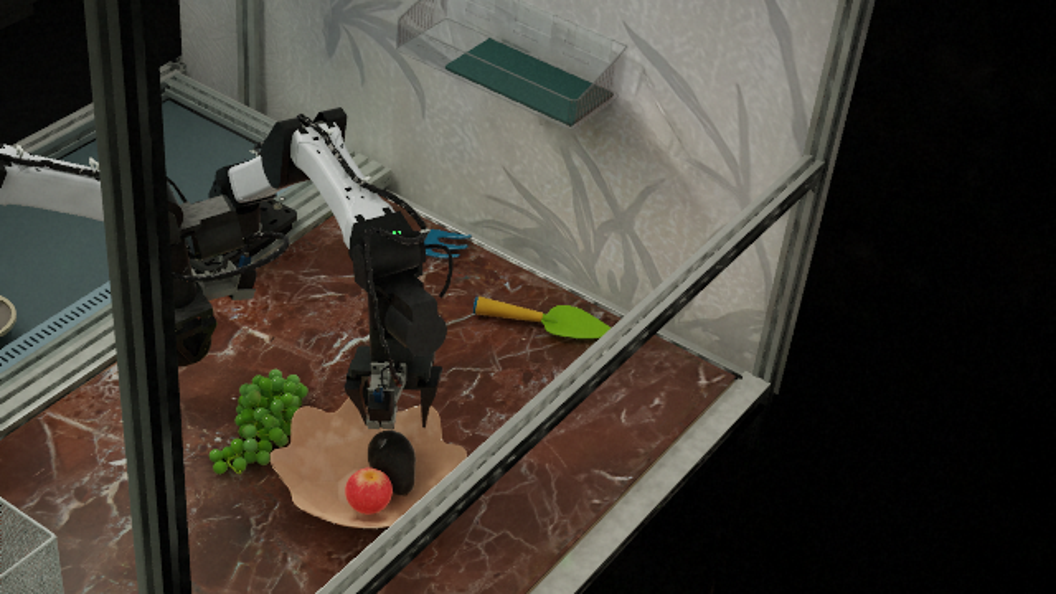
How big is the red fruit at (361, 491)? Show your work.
Actual size ≈ 6.0 cm
Endpoints: (345, 491), (392, 491)
Size in pixels = 392 − 345 = 47 px
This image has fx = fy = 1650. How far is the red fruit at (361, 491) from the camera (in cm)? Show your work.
Depth = focal length × actual size ÷ size in pixels = 1650 × 6.0 ÷ 47 = 210.6 cm
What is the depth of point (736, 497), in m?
2.604
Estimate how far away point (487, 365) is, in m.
2.407
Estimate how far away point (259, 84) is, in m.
2.849
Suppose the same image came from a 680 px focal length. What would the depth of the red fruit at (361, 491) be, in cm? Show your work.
Depth = focal length × actual size ÷ size in pixels = 680 × 6.0 ÷ 47 = 86.8 cm
